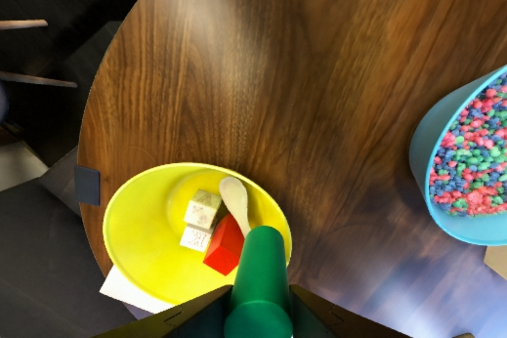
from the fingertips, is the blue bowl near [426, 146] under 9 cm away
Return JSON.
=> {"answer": false}
